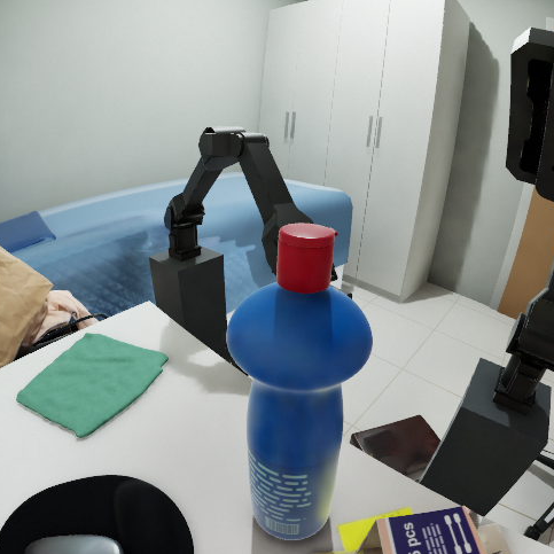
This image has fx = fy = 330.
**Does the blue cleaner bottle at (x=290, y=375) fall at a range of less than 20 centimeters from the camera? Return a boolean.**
true

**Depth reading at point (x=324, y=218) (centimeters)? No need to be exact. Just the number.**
177

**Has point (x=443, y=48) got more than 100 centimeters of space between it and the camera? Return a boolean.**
true

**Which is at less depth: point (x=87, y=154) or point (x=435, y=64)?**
point (x=435, y=64)

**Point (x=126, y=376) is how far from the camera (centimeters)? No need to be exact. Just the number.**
41

